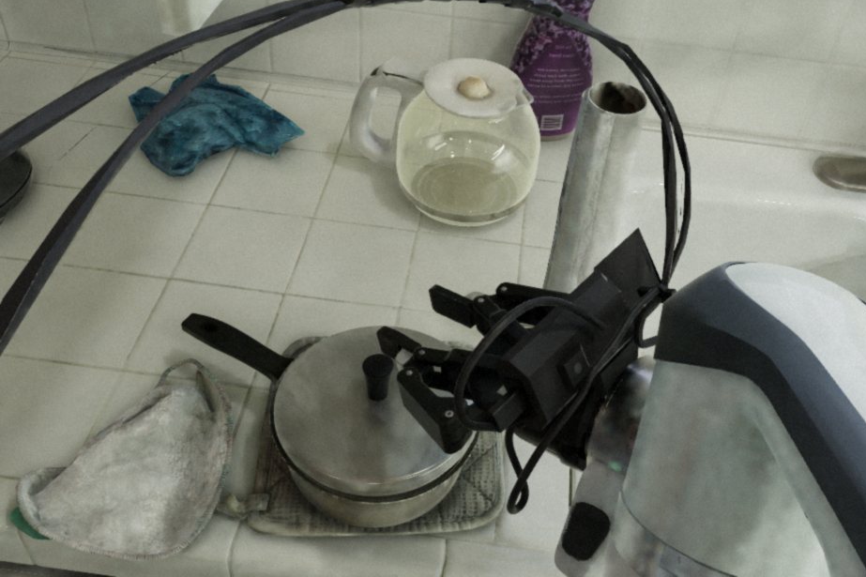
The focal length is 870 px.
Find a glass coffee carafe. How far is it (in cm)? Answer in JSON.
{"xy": [489, 116], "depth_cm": 84.8}
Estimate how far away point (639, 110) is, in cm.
64.6
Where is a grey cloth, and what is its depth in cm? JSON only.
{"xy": [129, 470], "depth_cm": 66.0}
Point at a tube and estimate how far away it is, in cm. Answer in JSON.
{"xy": [619, 115], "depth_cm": 61.6}
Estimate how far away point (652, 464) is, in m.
0.36
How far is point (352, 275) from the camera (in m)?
0.86
